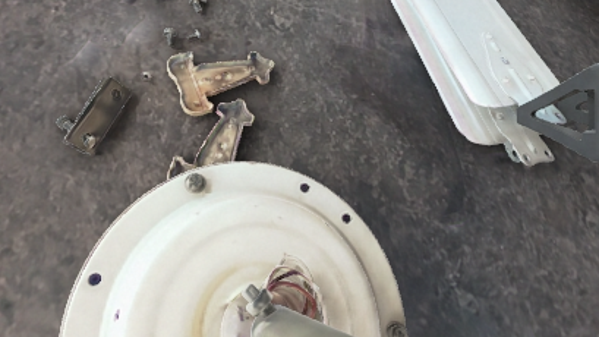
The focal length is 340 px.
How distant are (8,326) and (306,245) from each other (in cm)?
18.9

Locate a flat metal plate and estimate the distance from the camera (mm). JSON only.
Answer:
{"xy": [90, 122], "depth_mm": 235}

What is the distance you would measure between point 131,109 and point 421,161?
0.258 metres

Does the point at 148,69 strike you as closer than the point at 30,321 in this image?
No

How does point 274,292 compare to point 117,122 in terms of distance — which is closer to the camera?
point 274,292

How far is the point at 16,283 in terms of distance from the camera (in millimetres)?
202

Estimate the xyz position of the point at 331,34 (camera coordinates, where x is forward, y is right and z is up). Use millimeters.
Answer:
(341, 31, 139)

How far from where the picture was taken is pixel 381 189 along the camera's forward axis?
299mm

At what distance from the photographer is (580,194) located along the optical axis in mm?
363

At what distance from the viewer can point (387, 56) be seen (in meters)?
0.352

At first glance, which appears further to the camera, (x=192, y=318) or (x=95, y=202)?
(x=95, y=202)

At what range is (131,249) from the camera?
18.2 centimetres

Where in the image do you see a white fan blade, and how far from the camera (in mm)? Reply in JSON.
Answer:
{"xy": [464, 31], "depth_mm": 343}

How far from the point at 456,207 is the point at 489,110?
107 millimetres

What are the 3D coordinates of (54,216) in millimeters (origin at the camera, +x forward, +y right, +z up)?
(219, -169, -32)

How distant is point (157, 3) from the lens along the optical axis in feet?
0.964

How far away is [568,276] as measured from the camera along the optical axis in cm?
32.6

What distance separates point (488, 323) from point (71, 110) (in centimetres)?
36.8

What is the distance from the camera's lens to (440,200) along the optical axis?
0.313 m

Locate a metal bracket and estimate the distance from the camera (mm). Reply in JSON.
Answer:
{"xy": [194, 100], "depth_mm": 270}
